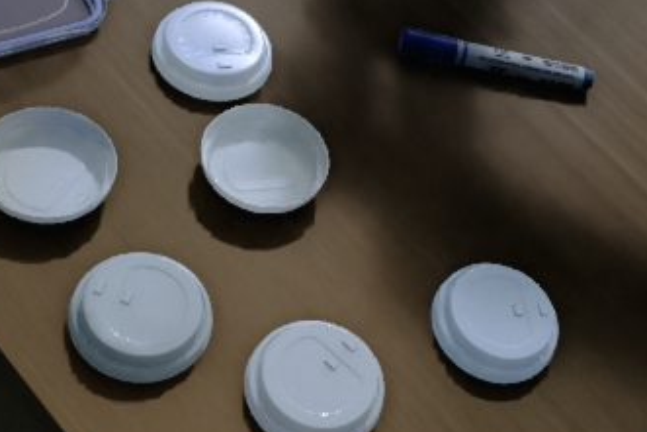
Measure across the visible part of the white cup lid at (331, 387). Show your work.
Real size ≈ 8.0 cm
Endpoints: (244, 387), (382, 387)
Apparent size = 382 − 244 = 138 px
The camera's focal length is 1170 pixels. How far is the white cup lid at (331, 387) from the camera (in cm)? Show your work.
Distance from the camera = focal length × real size / apparent size = 1170 × 8.0 / 138 = 67.8 cm
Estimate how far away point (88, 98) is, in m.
0.752
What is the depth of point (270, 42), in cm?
81.7
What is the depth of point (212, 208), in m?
0.728
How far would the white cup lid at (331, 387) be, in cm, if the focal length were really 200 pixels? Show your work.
Distance from the camera = focal length × real size / apparent size = 200 × 8.0 / 138 = 11.6 cm
